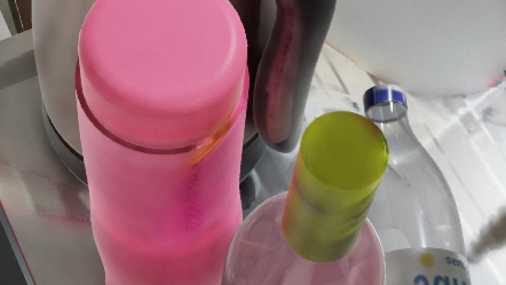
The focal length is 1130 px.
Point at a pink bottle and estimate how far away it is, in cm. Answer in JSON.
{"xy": [159, 196], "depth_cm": 48.6}
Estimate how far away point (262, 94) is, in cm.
61.6
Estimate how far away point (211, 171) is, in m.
0.478
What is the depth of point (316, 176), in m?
0.402
